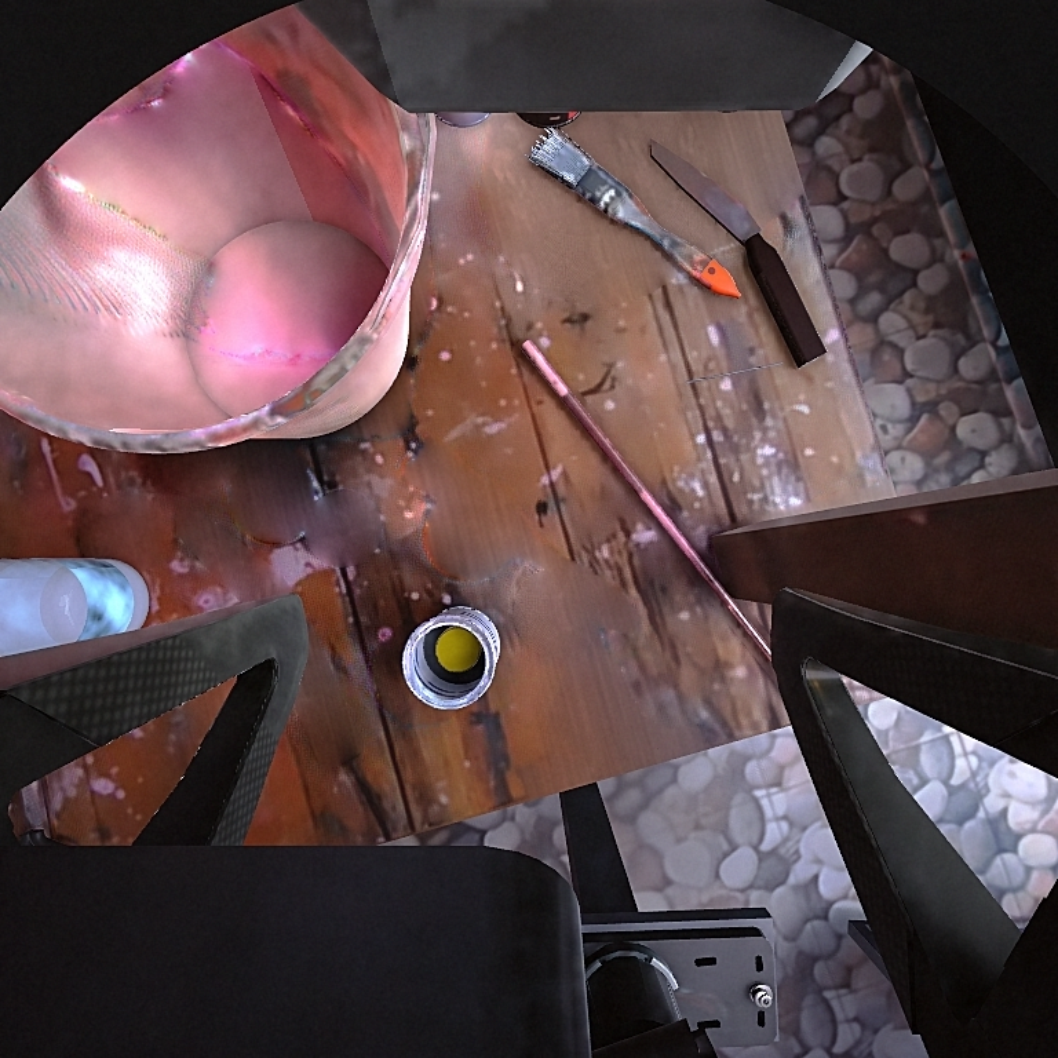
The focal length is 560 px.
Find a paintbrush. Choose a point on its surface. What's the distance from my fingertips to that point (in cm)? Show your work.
Where the fingertips would meet: pixel (538, 617), depth ≈ 11.2 cm
Paintbrush: pixel (624, 203), depth ≈ 40.9 cm
Ahead = object depth - fingertip depth = 40.9 - 11.2 = 29.7 cm
Right of the fingertips ≈ 6.8 cm
Down from the fingertips ≈ -25.6 cm
Distance = sqrt(ahead^2 + right^2 + down^2) = sqrt(29.7^2 + 6.8^2 + (-25.6)^2) = 39.8 cm
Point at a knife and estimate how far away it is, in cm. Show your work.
Pixel: (798, 342)
Opposite edges: (682, 158), (820, 356)
Apparent size = sqrt((820 - 682)^2 + (356 - 158)^2) = 241 px
True size ≈ 18.0 cm
Depth = focal length * true size / apparent size = 560 * 18.0 / 241 = 41.8 cm
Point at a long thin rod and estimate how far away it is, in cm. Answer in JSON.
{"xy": [579, 413], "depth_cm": 39.9}
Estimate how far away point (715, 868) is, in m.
1.083
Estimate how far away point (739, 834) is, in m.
1.087
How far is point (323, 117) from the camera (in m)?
0.322
